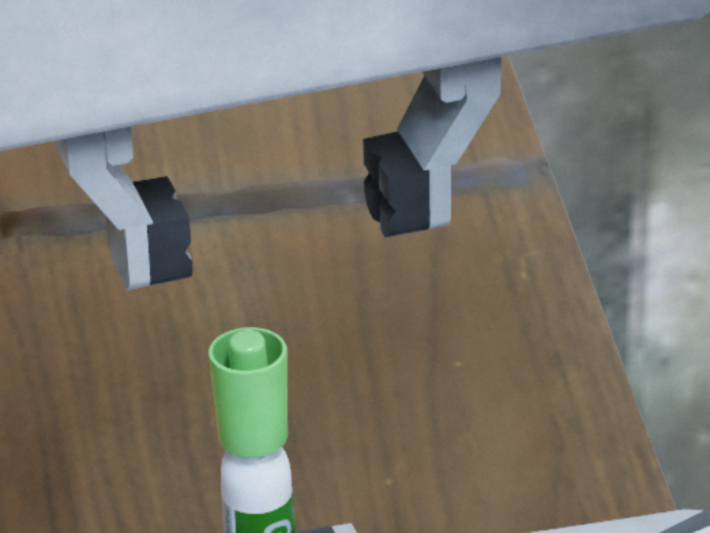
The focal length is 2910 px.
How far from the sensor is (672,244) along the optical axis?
1360mm

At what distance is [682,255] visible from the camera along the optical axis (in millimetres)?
1364

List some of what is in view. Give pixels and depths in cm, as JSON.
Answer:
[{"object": "green marker cap", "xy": [241, 382], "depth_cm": 63.3}]

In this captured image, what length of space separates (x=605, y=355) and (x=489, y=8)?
14.51 inches

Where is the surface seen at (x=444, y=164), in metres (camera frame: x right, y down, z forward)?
(0.020, -0.022, 0.635)

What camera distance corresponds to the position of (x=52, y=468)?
36.16 inches

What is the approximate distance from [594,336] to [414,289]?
0.07 meters

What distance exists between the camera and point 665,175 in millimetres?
1338

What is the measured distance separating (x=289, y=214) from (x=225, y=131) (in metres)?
0.06

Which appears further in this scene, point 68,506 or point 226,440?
point 68,506

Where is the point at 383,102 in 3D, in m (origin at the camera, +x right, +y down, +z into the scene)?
(0.011, -0.061, 1.096)

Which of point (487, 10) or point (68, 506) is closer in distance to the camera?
point (487, 10)

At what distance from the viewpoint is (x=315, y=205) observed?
3.408 feet

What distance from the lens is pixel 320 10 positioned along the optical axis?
1.946 feet

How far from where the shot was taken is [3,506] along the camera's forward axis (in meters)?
0.90

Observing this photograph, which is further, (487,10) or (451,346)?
(451,346)

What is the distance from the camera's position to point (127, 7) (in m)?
0.58

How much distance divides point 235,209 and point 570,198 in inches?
13.06
